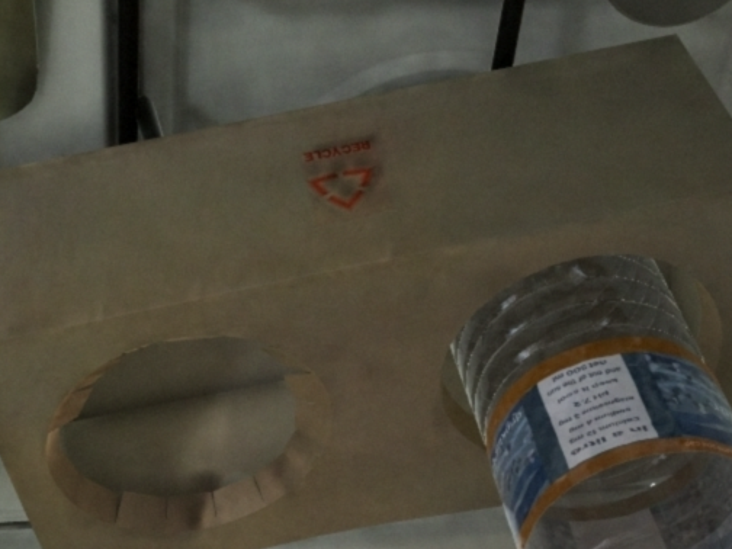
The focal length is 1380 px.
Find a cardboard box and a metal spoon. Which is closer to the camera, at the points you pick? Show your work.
Cardboard box: at (125, 283), depth ≈ 36.2 cm
Metal spoon: at (3, 39), depth ≈ 40.9 cm
Compare the depths: 36.2 < 40.9
Answer: cardboard box
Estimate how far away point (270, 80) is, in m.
0.467
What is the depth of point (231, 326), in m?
0.361
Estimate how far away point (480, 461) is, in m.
0.410
